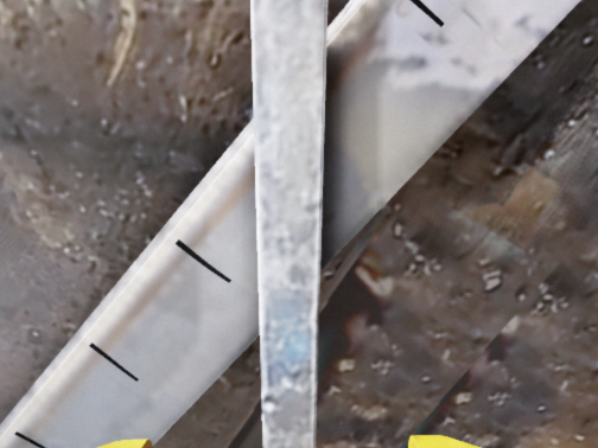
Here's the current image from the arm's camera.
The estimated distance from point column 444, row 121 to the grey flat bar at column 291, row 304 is 3.0 inches.
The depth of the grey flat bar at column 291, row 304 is 7.5 inches.
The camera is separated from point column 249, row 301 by 7.8 inches.
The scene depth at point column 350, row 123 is 6.9 inches.
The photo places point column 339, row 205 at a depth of 7.3 inches.
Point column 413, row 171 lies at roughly 7.2 inches from the camera.
